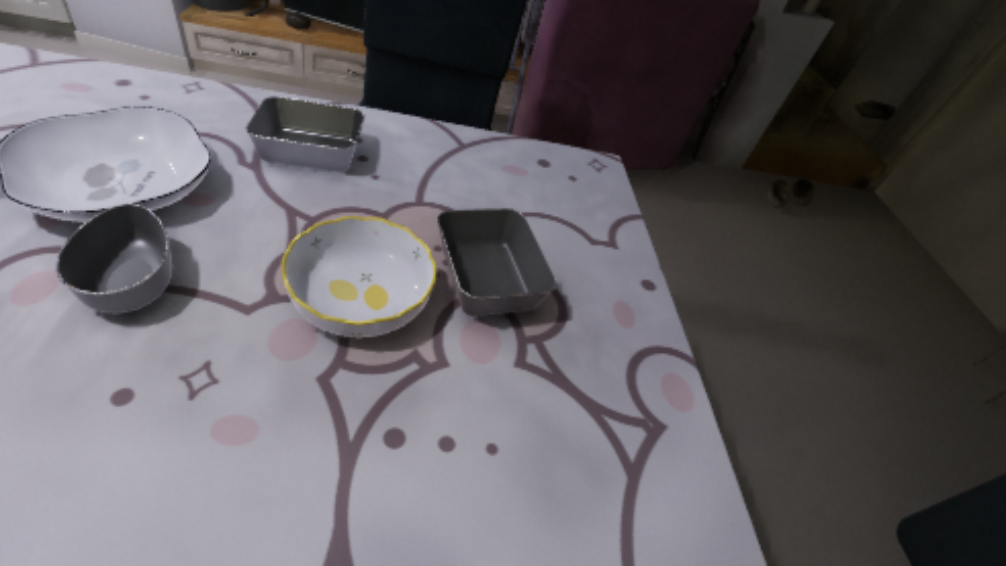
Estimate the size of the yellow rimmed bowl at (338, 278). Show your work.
Physical span ≈ 14.3 cm
Edges: (282, 276), (435, 276)
Span in the image = 435 - 282 = 153 px
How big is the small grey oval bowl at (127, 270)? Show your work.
Physical span ≈ 10.2 cm
Edges: (79, 301), (160, 220)
Span in the image = √((160 - 79)² + (301 - 220)²) = 115 px
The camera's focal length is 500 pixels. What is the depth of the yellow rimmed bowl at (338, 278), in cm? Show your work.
Depth = focal length · physical span / span in the image = 500 · 14.3 / 153 = 46.7 cm
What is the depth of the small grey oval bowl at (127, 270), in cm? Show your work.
Depth = focal length · physical span / span in the image = 500 · 10.2 / 115 = 44.3 cm
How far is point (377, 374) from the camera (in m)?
0.447
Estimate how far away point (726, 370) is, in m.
1.503
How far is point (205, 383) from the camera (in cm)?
41.4
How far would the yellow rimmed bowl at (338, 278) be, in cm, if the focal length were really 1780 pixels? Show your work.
Depth = focal length · physical span / span in the image = 1780 · 14.3 / 153 = 166.4 cm
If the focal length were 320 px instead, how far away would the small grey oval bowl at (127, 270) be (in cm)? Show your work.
Depth = focal length · physical span / span in the image = 320 · 10.2 / 115 = 28.4 cm
